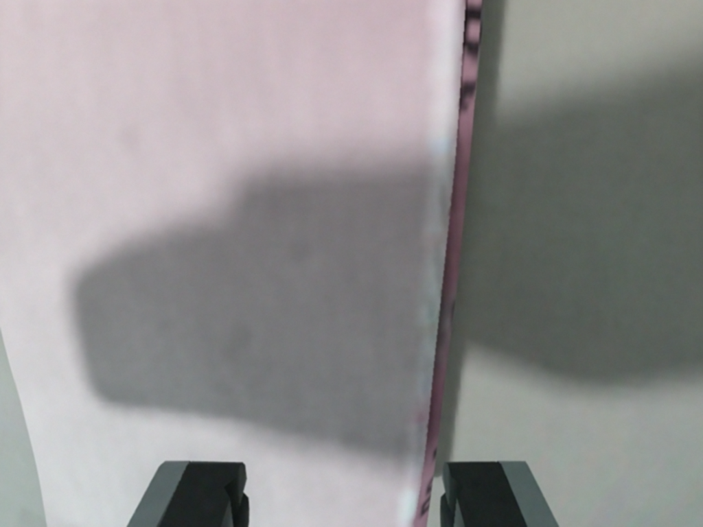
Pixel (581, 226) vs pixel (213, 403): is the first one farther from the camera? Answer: yes
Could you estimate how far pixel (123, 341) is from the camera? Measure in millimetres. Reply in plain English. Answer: About 118 millimeters from the camera.
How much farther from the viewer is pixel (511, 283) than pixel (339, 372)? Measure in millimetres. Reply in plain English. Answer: The gap is 37 millimeters.
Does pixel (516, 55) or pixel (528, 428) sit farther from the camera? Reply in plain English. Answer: Pixel (528, 428) is further.
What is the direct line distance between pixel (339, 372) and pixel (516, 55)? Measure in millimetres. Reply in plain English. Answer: Just about 98 millimeters.
